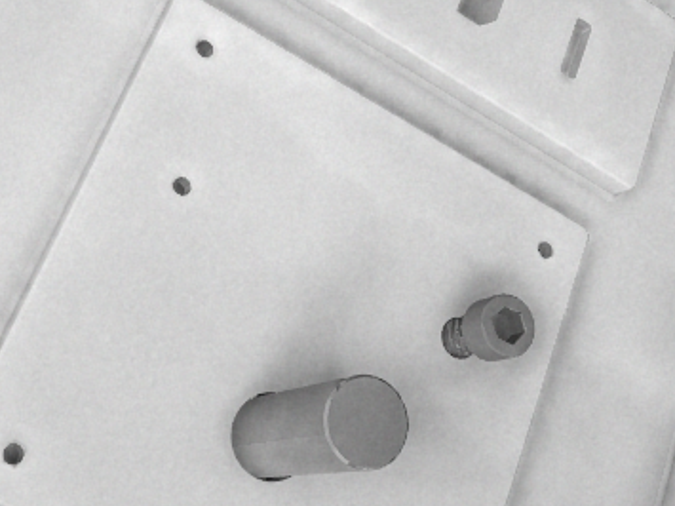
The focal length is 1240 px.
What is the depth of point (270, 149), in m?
0.260
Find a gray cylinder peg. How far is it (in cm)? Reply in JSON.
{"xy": [358, 411], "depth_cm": 20.9}
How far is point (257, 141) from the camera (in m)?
0.259
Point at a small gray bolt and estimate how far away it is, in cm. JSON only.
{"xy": [495, 330], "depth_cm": 25.0}
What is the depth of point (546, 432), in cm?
28.2
